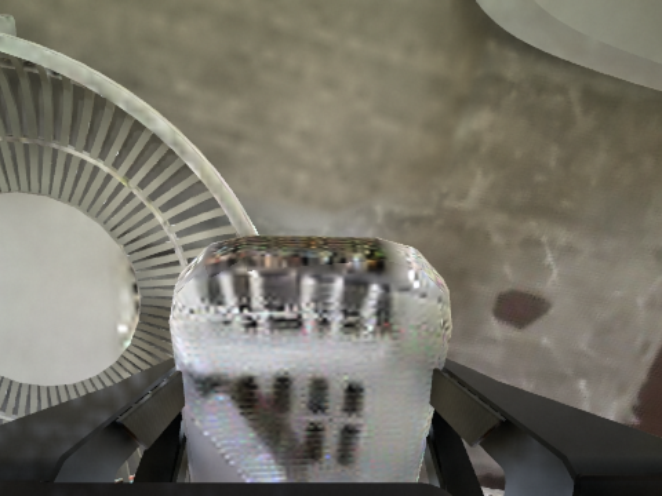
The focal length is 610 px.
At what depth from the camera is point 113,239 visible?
238 millimetres

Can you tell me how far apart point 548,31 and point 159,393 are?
154 millimetres

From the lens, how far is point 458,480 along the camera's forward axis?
135 mm

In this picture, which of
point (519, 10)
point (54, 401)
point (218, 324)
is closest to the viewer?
point (218, 324)

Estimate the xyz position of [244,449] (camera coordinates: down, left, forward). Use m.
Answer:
(0.046, 0.020, 0.139)

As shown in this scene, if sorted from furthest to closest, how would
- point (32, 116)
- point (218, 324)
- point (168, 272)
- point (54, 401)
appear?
point (54, 401), point (168, 272), point (32, 116), point (218, 324)

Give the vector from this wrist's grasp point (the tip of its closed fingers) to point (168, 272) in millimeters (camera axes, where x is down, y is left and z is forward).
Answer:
(-25, 60, 89)

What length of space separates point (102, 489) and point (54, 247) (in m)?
0.188

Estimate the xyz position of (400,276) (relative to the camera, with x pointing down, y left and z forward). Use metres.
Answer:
(0.006, -0.014, 0.125)

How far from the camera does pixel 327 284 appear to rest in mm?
124

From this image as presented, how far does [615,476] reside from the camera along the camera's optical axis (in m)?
0.078

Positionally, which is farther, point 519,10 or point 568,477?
point 519,10

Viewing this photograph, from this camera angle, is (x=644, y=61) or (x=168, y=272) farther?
(x=168, y=272)

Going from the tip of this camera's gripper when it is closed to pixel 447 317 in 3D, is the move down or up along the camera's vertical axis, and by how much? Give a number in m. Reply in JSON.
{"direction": "up", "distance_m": 0.020}

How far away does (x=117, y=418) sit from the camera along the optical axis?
3.87 inches

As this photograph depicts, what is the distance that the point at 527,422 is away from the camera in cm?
9.6

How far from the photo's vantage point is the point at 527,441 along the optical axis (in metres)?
0.092

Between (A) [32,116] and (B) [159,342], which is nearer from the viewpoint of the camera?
(A) [32,116]

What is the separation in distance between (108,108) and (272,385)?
130 mm

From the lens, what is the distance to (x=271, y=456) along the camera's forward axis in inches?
5.53

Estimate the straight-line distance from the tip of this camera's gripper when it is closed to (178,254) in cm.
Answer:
10.6

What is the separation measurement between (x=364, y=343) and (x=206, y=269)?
3.7 cm

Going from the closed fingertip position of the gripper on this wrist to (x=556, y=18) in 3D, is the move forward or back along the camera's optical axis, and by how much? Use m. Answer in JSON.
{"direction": "forward", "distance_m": 0.025}

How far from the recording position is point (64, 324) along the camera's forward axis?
0.823ft

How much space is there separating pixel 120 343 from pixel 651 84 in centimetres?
21.9

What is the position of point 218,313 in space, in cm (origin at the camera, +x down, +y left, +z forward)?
(1.4, 2.3, 12.5)

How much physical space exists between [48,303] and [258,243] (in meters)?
0.158
